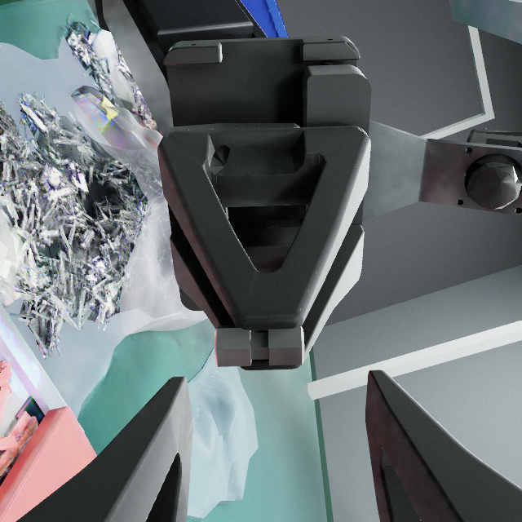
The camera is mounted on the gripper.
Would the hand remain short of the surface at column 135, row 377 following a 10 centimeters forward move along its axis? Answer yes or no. yes
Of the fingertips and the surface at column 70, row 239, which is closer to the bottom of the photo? the fingertips
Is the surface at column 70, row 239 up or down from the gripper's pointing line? down
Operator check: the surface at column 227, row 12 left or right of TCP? left
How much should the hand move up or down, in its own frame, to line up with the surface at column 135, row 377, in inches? 11.0 inches down
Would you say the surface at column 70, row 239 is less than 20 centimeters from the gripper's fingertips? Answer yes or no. no
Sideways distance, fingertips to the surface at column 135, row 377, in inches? 5.0 inches left
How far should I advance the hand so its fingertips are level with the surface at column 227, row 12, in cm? 27.6 centimeters
